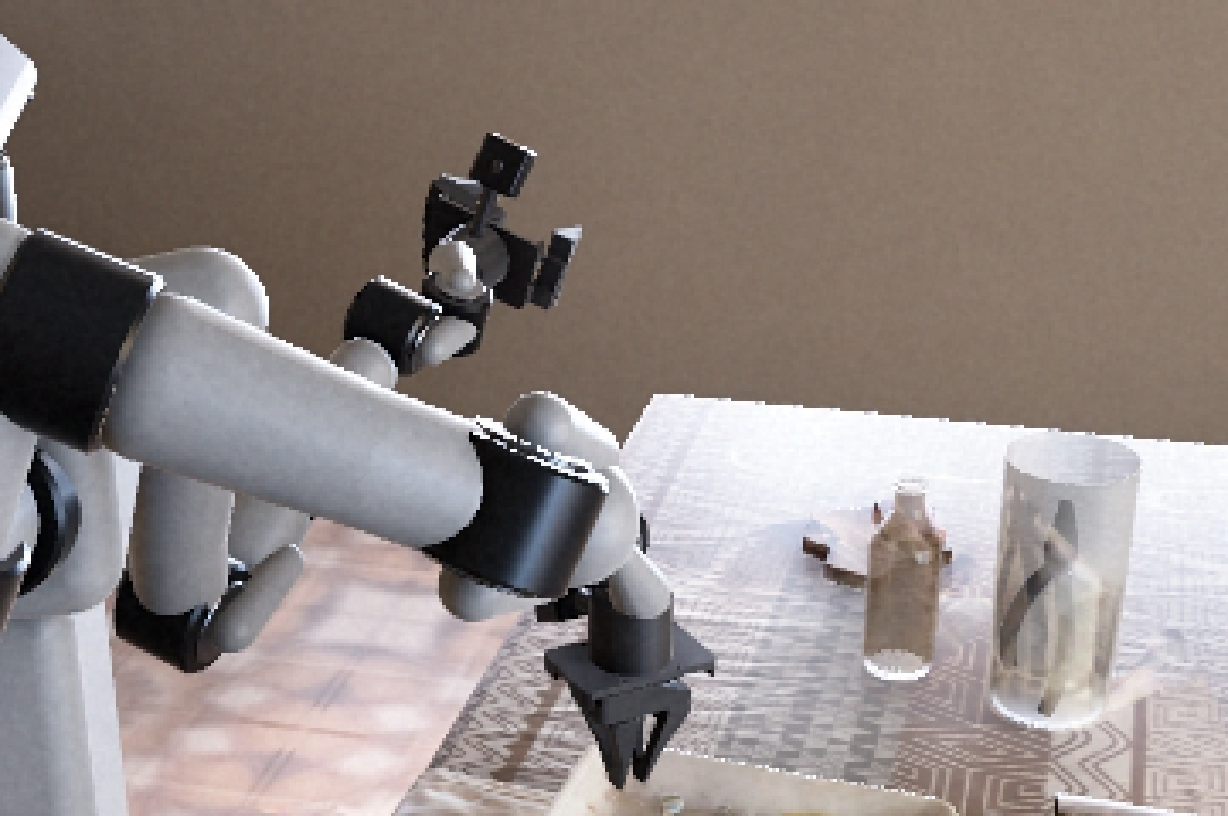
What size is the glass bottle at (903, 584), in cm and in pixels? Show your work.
Physical size ≈ 15.6 cm
Edge pixels: (896, 679), (910, 493)
Apparent size = √((910 − 896)² + (679 − 493)²) = 187 px
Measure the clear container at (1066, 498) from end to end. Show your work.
Physical size ≈ 22.7 cm
Edge pixels: (1050, 727), (1075, 432)
Apparent size = √((1075 − 1050)² + (727 − 432)²) = 296 px
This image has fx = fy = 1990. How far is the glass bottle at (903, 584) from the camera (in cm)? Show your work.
Distance = focal length × physical size ÷ apparent size = 1990 × 15.6 ÷ 187 = 166.0 cm
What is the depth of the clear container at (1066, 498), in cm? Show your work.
Distance = focal length × physical size ÷ apparent size = 1990 × 22.7 ÷ 296 = 152.6 cm
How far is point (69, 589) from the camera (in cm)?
101.6
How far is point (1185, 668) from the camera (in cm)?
162.9
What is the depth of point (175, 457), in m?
0.90
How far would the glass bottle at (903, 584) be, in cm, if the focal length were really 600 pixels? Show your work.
Distance = focal length × physical size ÷ apparent size = 600 × 15.6 ÷ 187 = 50.1 cm
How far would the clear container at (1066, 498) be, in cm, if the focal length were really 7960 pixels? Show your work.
Distance = focal length × physical size ÷ apparent size = 7960 × 22.7 ÷ 296 = 610.4 cm
